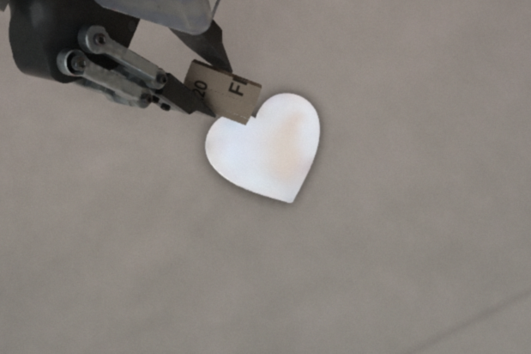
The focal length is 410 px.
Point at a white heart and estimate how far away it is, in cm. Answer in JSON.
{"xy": [284, 149], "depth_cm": 31.2}
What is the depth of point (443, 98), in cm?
33.5
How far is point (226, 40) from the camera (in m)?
0.326
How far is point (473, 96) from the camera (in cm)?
33.7
